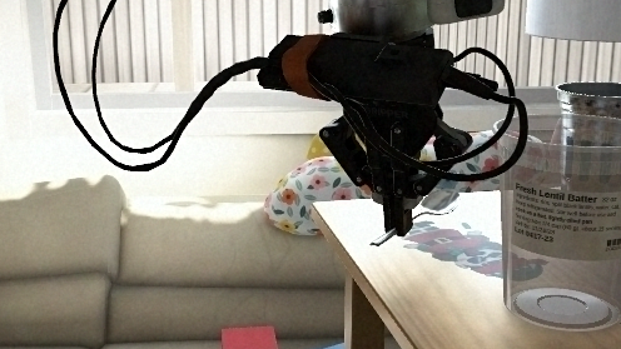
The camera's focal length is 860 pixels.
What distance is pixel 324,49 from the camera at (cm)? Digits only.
61.3
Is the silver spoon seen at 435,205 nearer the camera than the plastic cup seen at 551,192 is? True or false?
False.
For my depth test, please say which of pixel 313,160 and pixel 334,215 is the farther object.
pixel 313,160
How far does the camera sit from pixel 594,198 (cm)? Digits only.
57.9
